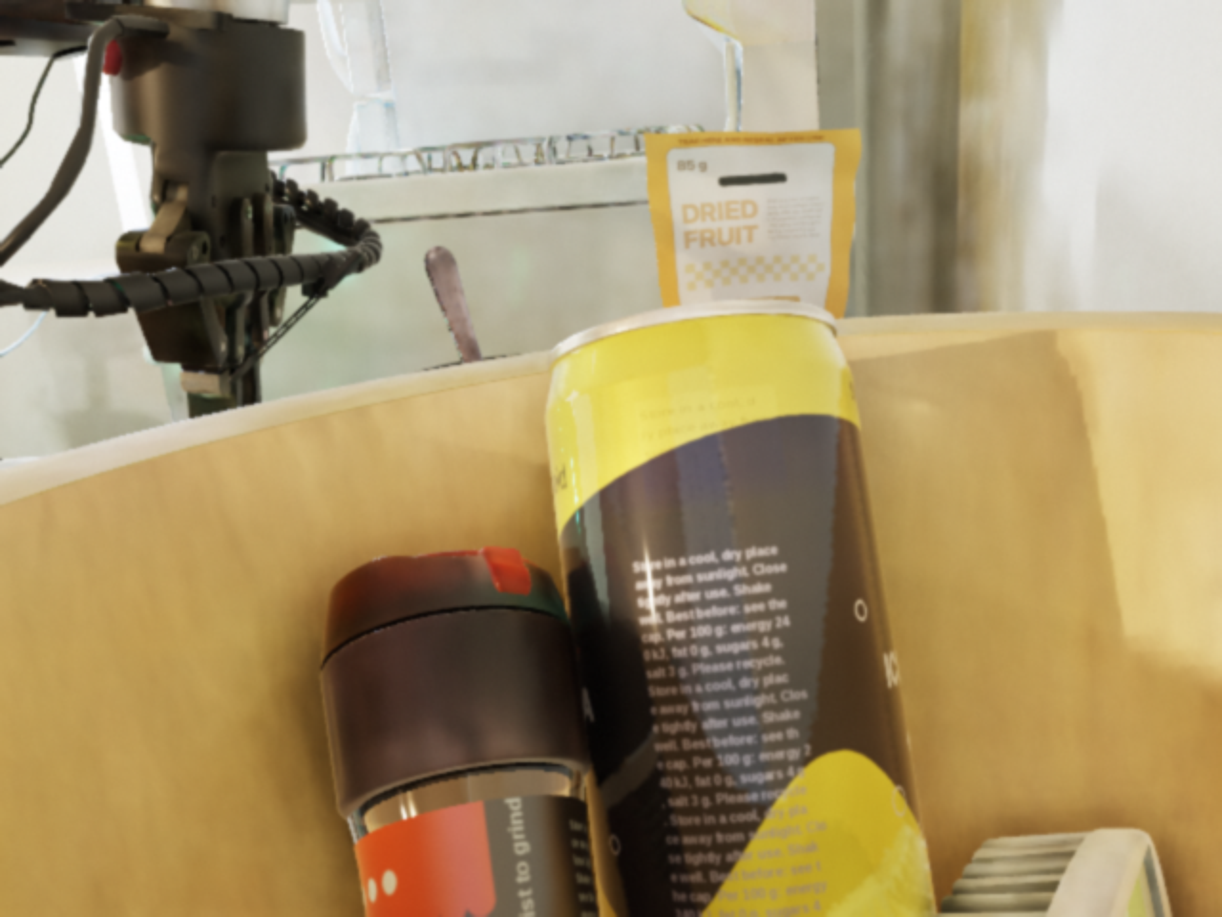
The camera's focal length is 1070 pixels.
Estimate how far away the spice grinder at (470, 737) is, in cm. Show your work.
Physical span ~ 3.9 cm
Edges: (330, 751), (586, 727)
Apparent span = sqrt((586 - 330)**2 + (751 - 727)**2) = 257 px
Distance from the camera = focal length * physical span / apparent span = 1070 * 3.9 / 257 = 16.2 cm
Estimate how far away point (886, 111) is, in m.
1.82
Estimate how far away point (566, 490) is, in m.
0.18
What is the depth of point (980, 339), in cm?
22.4
